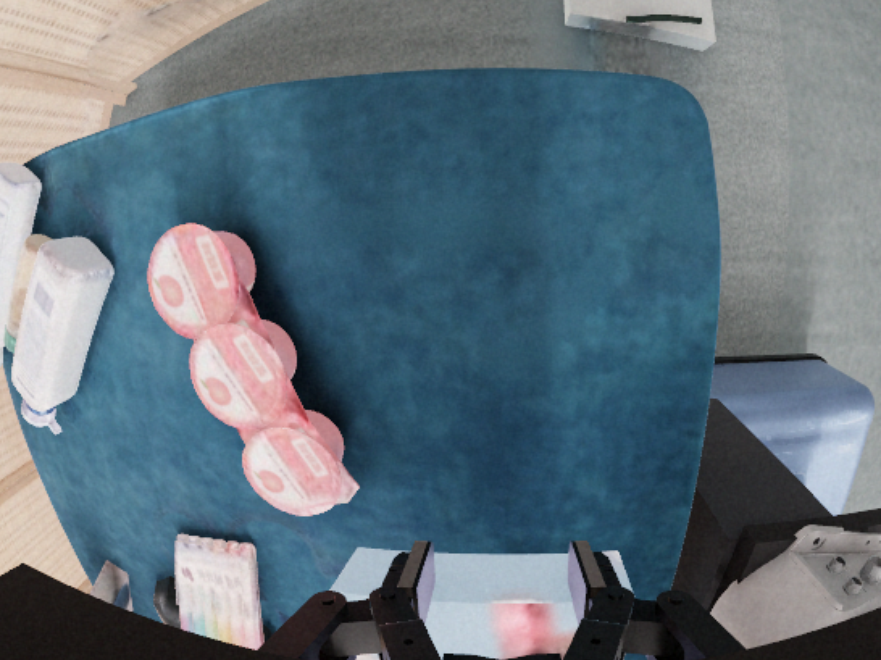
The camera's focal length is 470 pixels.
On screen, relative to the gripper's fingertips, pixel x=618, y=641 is lower.
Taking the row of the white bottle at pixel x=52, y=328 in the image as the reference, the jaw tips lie below it.
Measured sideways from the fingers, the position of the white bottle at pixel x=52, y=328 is 34.4 cm left.
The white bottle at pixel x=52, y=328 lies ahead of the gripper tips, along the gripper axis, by 8.1 cm.
